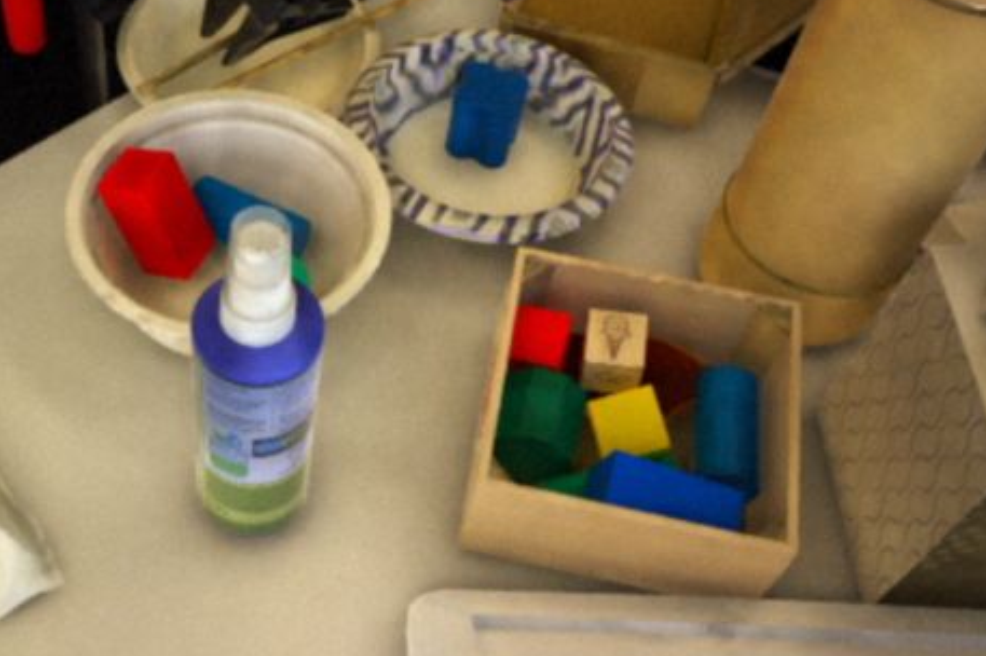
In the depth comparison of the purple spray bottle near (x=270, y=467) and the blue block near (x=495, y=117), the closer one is the purple spray bottle.
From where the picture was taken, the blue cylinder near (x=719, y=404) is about 23 in away.
